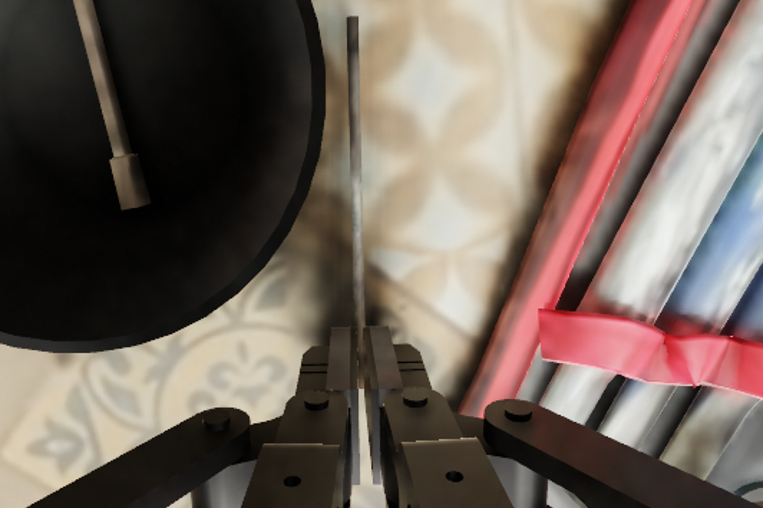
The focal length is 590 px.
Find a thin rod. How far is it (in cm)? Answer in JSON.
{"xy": [354, 65], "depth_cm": 14.1}
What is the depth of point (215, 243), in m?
0.134
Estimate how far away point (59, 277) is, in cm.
13.4
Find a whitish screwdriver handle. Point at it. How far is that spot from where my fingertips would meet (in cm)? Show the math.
Where the fingertips would meet: at (361, 372), depth: about 15.2 cm
Whitish screwdriver handle: at (720, 131), depth: about 13.4 cm
Forward = object depth - fingertip depth = 13.4 - 15.2 = -1.8 cm
Right of the fingertips: about 8.1 cm
Down from the fingertips: about -5.9 cm
Straight-line distance = sqrt(forward^2 + right^2 + down^2) = sqrt((-1.8)^2 + 8.1^2 + (-5.9)^2) = 10.2 cm
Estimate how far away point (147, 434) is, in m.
0.169
